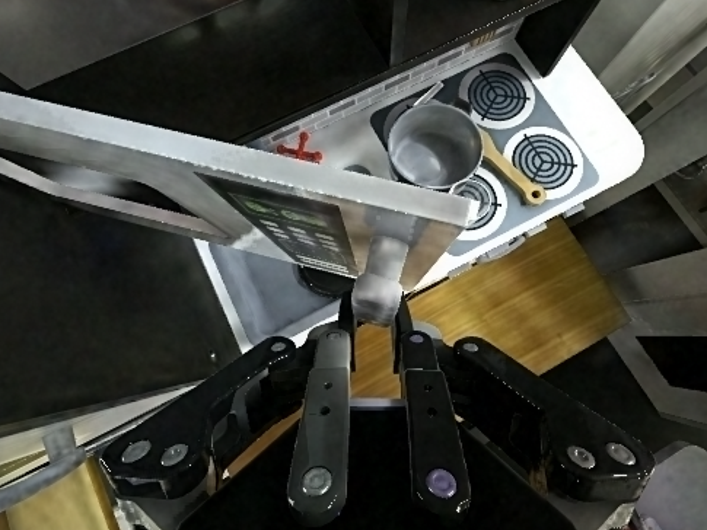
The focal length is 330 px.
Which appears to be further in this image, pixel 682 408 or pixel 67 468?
pixel 682 408

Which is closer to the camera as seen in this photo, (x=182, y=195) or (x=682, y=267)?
(x=182, y=195)

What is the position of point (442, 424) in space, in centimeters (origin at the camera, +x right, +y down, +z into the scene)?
(2.2, 3.9, 7.7)

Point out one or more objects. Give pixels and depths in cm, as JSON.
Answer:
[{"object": "wooden utensil", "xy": [506, 166], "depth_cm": 46.0}, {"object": "grey pot", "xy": [424, 155], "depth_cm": 48.0}, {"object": "microwave door", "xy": [182, 175], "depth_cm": 11.2}]

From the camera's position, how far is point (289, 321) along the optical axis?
51.3 centimetres

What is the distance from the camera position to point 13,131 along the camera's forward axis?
116mm

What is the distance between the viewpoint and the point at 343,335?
0.12 metres

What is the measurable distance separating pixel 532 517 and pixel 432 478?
0.071 ft

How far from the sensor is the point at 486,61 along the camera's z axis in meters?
0.51

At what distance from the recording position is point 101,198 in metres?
0.23

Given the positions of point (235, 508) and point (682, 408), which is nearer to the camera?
point (235, 508)

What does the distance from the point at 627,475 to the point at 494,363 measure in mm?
41

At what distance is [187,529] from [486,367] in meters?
0.09

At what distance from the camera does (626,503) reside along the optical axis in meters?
0.07

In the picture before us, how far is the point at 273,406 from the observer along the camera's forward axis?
12.0cm

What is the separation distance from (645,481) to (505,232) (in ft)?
1.38

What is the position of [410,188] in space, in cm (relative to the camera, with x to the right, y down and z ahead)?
(1.6, -2.2, 9.2)

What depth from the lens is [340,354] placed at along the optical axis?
4.33 inches
